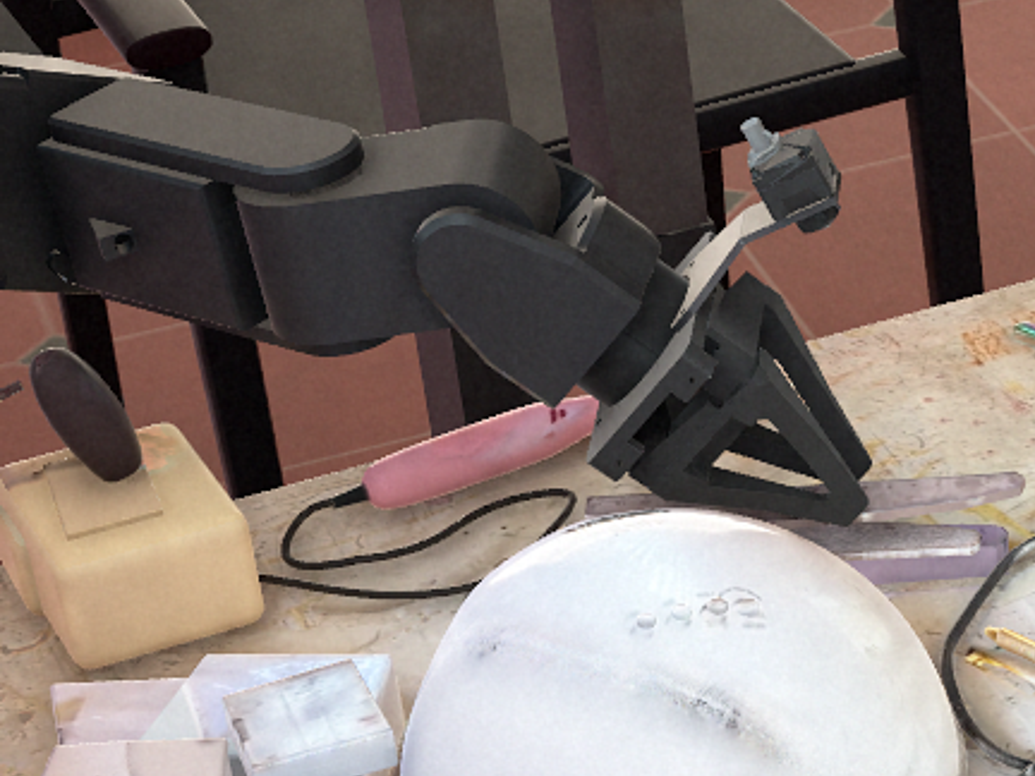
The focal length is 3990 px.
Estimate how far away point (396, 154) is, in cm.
147.4
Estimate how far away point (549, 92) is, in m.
2.562
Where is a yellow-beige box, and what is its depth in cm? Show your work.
Location: (97, 578)
Opposite edges: (107, 481), (155, 651)
Size in the image = √((155 − 107)² + (651 − 481)²) = 177 px
Real size ≈ 7.0 cm
Depth = focal length × real size / size in the image = 3990 × 7.0 / 177 = 157.8 cm
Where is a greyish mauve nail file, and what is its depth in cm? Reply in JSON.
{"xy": [969, 494], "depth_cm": 152.9}
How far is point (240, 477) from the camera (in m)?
2.481
